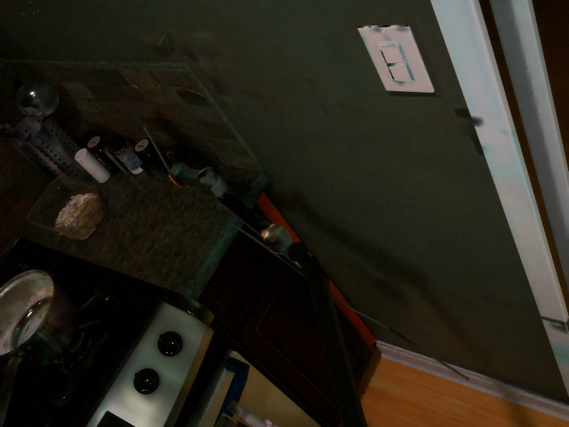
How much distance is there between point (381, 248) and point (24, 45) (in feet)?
2.96

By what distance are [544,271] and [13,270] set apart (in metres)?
1.16

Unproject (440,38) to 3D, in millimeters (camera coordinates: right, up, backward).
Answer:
(192, 216, -789)

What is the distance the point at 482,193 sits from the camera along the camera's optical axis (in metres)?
1.02

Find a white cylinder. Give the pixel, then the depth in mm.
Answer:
(87, 164), 1526 mm

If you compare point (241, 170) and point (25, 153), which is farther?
point (25, 153)

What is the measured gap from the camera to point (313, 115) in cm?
107.6

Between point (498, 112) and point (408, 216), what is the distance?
1.330 ft

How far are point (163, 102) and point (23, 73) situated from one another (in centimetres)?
45.9

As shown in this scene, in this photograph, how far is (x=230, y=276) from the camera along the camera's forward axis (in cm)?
134.8

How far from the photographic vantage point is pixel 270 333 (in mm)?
1485

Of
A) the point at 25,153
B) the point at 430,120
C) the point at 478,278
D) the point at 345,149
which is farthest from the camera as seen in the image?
the point at 25,153

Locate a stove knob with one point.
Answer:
(144, 386)

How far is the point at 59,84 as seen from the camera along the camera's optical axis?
1.47m

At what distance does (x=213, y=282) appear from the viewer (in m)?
1.30

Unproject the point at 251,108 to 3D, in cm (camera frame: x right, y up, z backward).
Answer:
(-5.9, 18.9, -115.7)

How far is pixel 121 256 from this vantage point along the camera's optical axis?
137.2 centimetres

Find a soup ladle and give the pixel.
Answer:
(31, 105)

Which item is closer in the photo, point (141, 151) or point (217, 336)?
point (217, 336)

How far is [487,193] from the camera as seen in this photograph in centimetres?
101.8

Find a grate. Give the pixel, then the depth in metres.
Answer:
[84, 367], 1.182 metres
